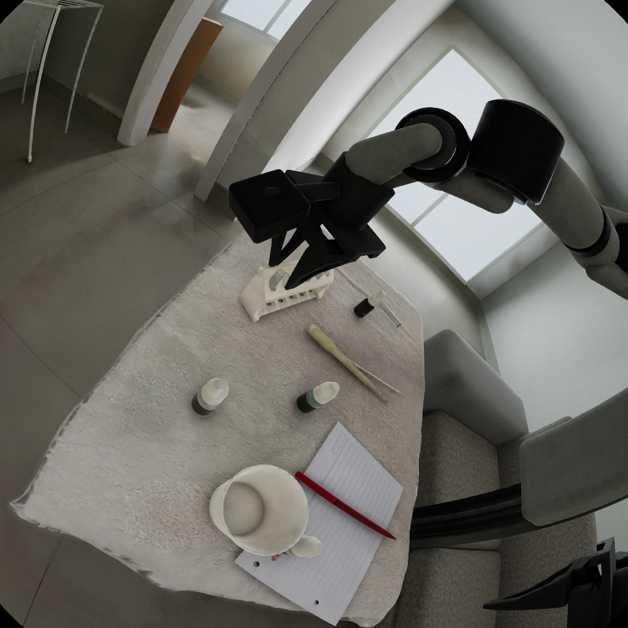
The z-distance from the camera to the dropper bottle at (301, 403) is 11.9 inches.
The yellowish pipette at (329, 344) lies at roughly 15.0 inches from the camera.
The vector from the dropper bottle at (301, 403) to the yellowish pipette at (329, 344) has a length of 3.9 inches.
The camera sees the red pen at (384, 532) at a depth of 10.4 inches.
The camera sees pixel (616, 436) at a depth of 10.2 inches.
